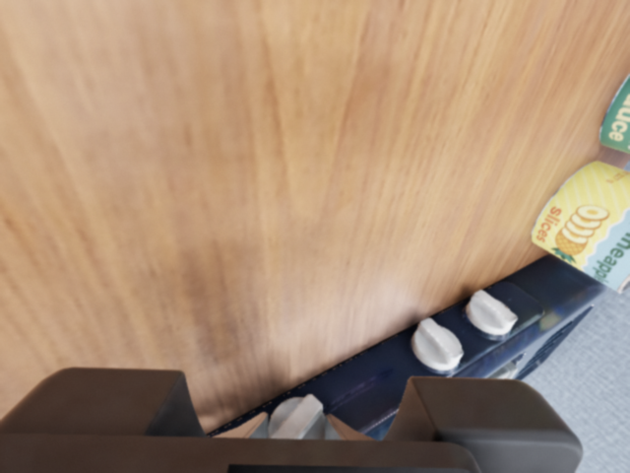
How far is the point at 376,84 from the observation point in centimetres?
8.8

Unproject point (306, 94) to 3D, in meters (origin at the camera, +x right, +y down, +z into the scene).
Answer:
(-0.002, -0.036, 0.079)

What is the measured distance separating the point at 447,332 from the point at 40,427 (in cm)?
18.7

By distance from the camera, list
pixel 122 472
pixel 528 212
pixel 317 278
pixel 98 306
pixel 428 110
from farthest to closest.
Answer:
pixel 528 212 > pixel 317 278 > pixel 428 110 > pixel 98 306 > pixel 122 472

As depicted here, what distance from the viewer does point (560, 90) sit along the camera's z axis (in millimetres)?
137

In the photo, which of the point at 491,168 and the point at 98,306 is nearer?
the point at 98,306

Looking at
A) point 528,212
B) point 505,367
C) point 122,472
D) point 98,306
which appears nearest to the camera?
point 122,472

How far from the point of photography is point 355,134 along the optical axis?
0.309ft

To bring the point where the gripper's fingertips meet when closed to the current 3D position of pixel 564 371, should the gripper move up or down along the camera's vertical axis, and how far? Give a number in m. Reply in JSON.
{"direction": "down", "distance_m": 0.061}

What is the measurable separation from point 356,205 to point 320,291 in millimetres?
41

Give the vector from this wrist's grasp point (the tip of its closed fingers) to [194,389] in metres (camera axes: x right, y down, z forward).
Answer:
(-0.039, -0.024, -0.019)

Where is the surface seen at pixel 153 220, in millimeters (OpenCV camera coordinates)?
(-40, -4, 78)

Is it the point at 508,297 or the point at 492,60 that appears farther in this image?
the point at 508,297

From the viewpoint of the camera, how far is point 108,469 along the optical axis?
1.27 inches

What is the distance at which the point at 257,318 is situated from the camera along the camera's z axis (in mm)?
120

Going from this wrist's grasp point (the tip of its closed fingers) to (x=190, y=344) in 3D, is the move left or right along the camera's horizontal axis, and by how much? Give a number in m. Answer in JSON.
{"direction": "left", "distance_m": 0.034}

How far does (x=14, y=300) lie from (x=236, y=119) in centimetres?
6.6

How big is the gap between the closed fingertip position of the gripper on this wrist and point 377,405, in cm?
4.3

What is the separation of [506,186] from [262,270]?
0.444 feet

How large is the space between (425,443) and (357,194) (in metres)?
0.083

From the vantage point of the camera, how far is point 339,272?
0.426 feet

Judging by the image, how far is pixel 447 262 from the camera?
0.583 feet

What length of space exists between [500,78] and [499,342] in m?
0.153

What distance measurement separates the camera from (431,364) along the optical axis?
17.0cm

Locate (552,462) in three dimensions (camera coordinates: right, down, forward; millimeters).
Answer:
(31, 30, 41)

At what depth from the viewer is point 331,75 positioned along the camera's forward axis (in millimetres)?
80

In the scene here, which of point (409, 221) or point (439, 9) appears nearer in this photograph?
point (439, 9)
